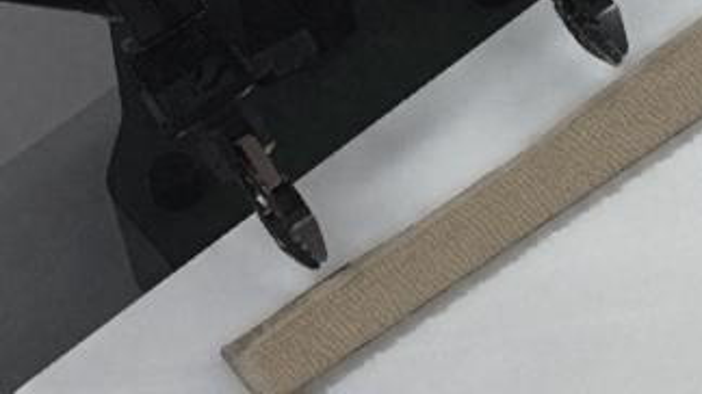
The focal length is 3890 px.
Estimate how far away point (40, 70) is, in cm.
519.2
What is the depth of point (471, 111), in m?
4.121
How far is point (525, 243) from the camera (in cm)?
401.1
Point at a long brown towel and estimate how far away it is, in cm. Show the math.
Pixel: (505, 195)
Edge pixels: (521, 151), (562, 211)
Size in pixels = √((562 - 521)² + (211 - 151)²) = 73 px
Physical size ≈ 7.6 cm
Distance from the camera = focal length × physical size / size in pixels = 3890 × 7.6 / 73 = 405.0 cm
